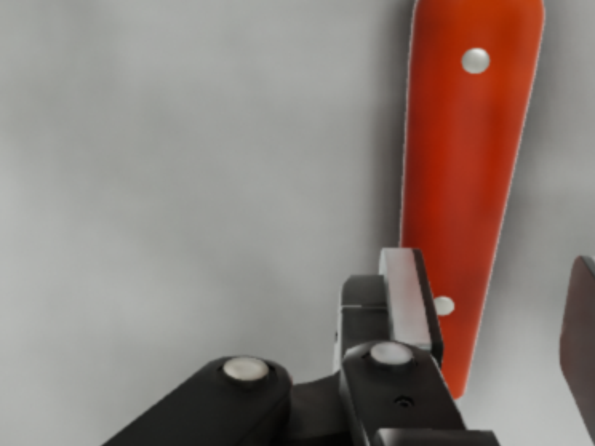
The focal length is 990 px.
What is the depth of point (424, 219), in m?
0.18
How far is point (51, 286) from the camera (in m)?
0.21
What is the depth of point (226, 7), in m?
0.17
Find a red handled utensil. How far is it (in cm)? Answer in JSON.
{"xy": [463, 31], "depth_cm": 16.1}
